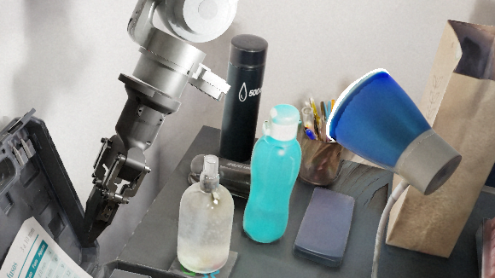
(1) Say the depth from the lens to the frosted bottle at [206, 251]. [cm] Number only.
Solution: 86.6
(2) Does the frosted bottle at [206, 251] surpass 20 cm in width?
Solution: Nope
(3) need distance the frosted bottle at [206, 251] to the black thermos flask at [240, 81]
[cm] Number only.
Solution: 32.7
